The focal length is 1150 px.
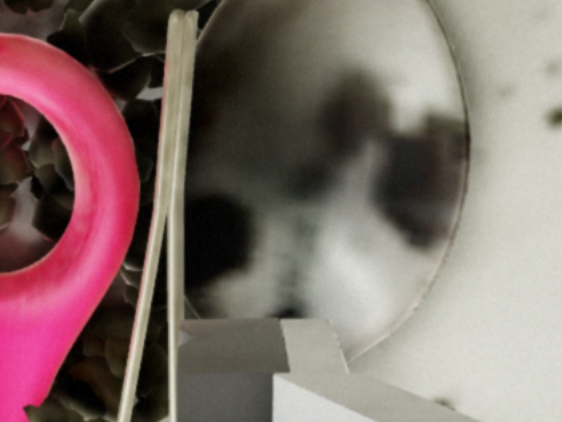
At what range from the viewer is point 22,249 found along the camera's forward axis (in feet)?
0.446

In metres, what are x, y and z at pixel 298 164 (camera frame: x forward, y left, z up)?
(0.132, -0.002, 0.005)

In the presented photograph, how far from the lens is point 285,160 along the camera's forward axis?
0.432ft

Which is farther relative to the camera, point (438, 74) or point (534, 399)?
point (534, 399)

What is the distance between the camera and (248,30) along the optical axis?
12.4 centimetres

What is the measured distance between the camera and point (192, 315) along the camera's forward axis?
140 millimetres

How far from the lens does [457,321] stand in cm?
14.3

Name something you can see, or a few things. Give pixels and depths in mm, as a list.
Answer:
- tweezers (170, 184): 120 mm
- pink handled scissors (19, 306): 128 mm

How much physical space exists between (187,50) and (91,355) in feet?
0.136

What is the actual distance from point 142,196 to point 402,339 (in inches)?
1.49

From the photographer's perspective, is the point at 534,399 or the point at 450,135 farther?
the point at 534,399

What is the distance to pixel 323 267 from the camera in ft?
0.442

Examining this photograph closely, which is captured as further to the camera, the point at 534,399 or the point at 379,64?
the point at 534,399

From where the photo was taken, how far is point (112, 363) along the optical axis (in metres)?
0.135

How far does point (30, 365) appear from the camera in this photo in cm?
13.0

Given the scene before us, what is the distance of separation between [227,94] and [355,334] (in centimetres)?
3.1

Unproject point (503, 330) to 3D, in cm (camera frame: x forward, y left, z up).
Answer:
(14.4, -2.7, -1.5)
